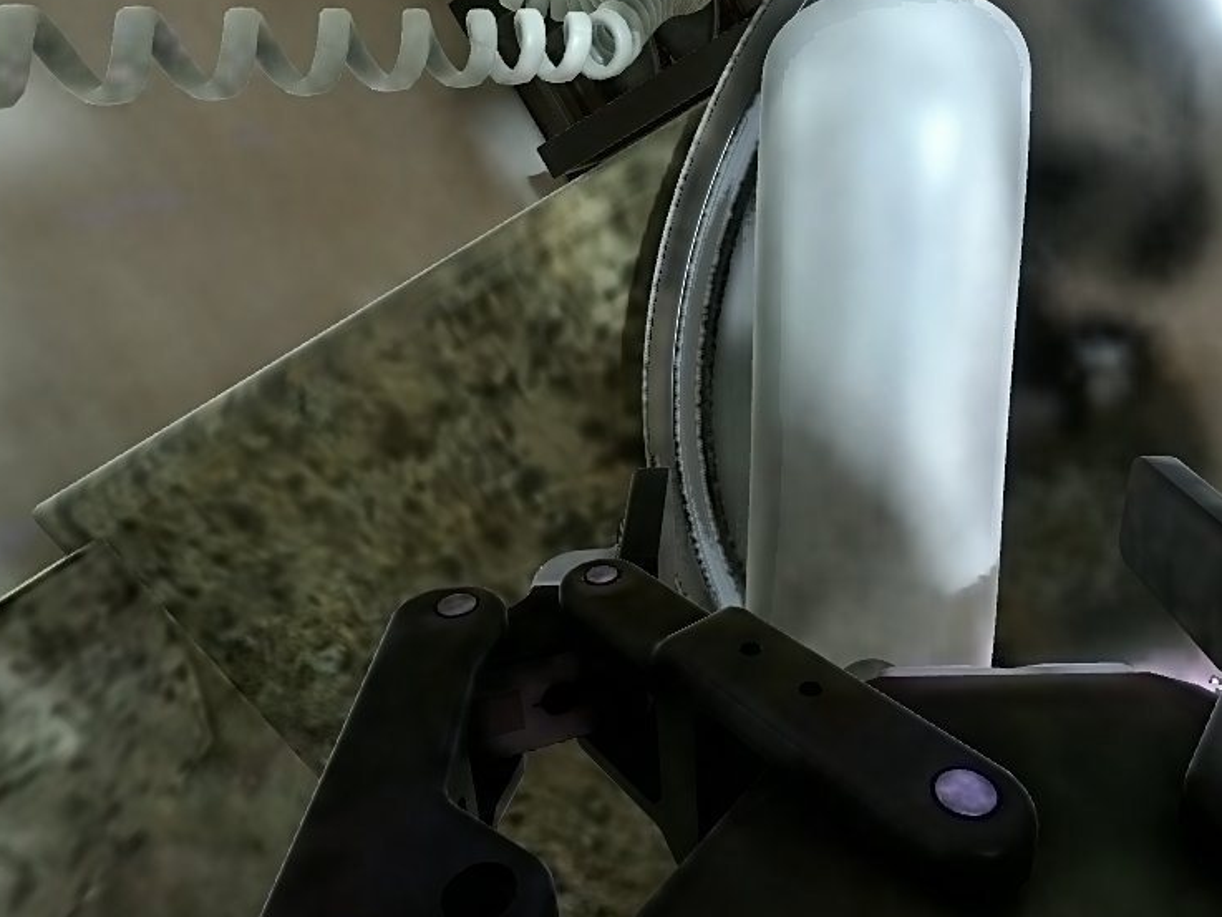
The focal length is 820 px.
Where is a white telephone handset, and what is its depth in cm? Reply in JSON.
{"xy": [841, 178], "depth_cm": 14.7}
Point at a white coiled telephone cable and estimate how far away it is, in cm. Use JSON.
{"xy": [604, 19], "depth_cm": 17.4}
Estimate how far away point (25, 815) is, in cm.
19.1
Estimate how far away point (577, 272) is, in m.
0.20
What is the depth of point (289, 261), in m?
0.41
